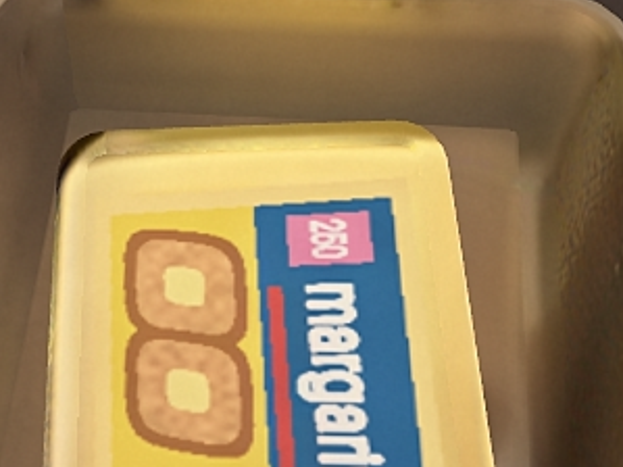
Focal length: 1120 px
From the camera's viewpoint, the closer of the spot at pixel <513, 61> and the spot at pixel <615, 355> is the spot at pixel <615, 355>.
Relative to the camera, the spot at pixel <117, 182> sits at a depth of 11.4 in.
In camera coordinates, the spot at pixel <236, 403> has a depth of 10.3 in.
